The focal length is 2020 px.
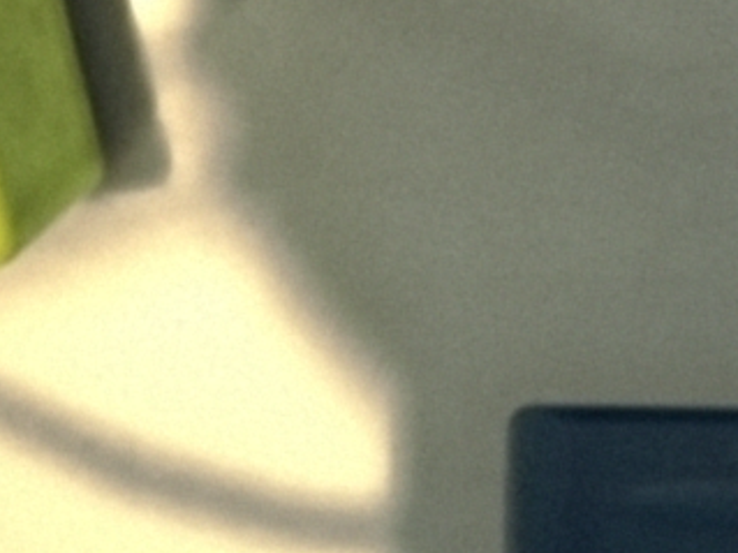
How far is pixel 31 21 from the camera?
23.1 cm

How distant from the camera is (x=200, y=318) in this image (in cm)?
25.8

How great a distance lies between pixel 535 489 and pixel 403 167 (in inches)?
4.05

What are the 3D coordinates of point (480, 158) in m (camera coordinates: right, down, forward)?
(0.014, -0.015, 0.253)

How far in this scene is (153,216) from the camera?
0.256 m

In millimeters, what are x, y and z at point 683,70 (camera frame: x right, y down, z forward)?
(39, -26, 249)

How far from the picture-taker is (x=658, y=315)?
256 mm

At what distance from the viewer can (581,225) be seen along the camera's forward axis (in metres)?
0.254

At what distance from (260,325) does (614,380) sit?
46mm

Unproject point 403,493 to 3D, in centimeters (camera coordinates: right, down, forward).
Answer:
(0.5, 2.8, 26.2)

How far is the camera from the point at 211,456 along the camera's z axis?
0.262 meters

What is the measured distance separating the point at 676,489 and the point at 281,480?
112 millimetres

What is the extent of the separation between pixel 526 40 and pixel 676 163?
0.96 inches

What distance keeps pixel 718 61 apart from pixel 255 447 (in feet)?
0.251

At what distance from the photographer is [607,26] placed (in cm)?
24.9

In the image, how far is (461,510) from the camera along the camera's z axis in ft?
0.860

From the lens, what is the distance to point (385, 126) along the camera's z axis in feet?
0.828
